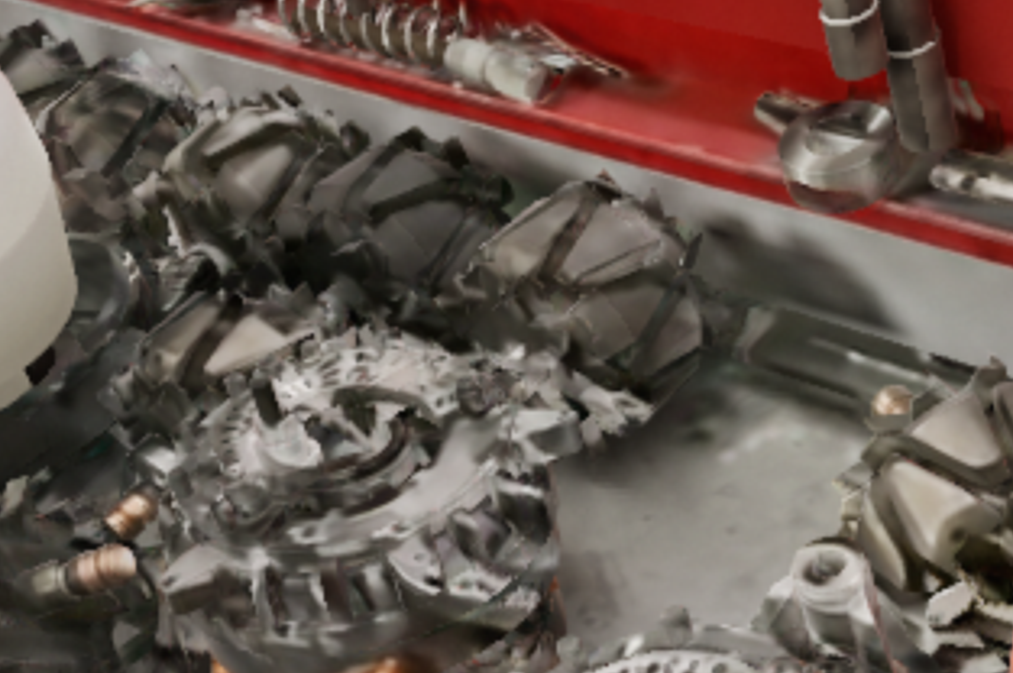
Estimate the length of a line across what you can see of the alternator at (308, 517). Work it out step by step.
Physical size ≈ 13.0 cm
Endpoints: (162, 494), (559, 558)
Size in the image = √((559 − 162)² + (558 − 494)²) = 402 px
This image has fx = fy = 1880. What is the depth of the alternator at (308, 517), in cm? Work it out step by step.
Depth = focal length × physical size / size in the image = 1880 × 13.0 / 402 = 60.8 cm
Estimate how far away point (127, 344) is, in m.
0.727
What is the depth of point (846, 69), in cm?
53.3
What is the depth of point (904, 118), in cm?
55.4
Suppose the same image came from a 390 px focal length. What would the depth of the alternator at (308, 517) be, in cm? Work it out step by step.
Depth = focal length × physical size / size in the image = 390 × 13.0 / 402 = 12.6 cm
